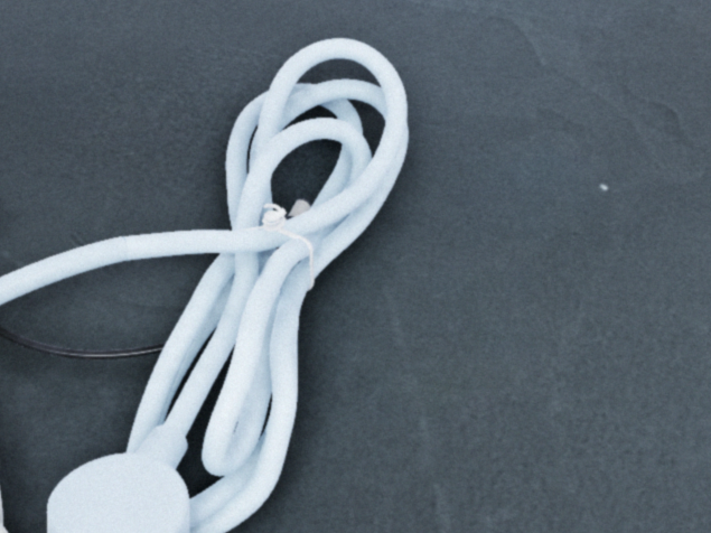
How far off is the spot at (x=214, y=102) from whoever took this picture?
45.6 cm
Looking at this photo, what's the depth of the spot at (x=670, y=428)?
38.1 cm
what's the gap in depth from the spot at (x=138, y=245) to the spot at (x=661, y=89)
11.6 cm
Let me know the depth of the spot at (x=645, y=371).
39.3 cm
